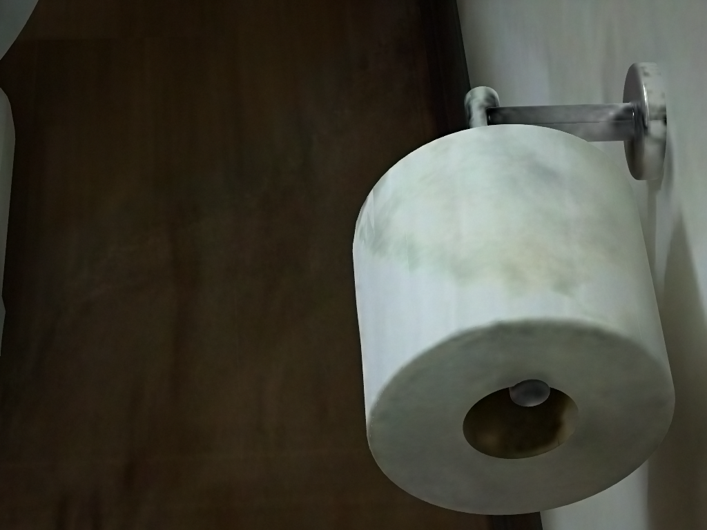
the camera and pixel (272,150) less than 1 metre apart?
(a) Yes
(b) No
(b)
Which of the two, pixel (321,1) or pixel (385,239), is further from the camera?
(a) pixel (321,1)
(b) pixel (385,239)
(a)
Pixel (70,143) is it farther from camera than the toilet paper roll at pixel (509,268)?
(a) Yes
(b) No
(a)
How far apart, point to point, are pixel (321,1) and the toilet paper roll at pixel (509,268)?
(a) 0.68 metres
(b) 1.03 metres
(b)
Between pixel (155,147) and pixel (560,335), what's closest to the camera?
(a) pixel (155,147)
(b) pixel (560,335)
(b)
